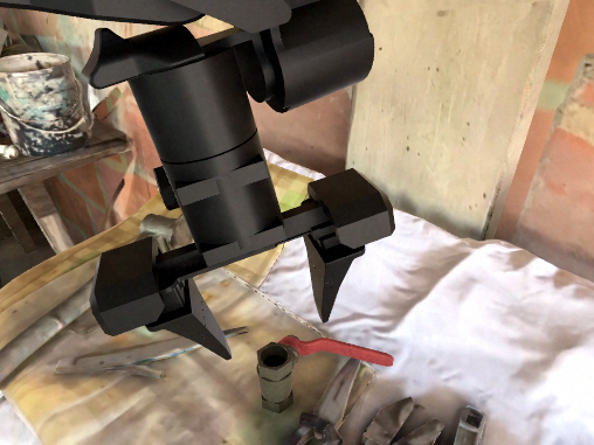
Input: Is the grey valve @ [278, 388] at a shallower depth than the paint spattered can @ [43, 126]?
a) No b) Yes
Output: b
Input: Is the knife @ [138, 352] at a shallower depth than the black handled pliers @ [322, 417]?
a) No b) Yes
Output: a
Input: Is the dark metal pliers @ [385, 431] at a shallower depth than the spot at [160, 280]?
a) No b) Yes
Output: a
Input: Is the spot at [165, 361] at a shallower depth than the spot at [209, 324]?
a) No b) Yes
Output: a
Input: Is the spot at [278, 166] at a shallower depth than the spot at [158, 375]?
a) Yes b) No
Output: b
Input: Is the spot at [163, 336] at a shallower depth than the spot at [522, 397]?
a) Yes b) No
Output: b
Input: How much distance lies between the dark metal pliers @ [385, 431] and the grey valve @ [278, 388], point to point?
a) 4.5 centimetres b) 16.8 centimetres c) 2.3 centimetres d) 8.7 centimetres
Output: d
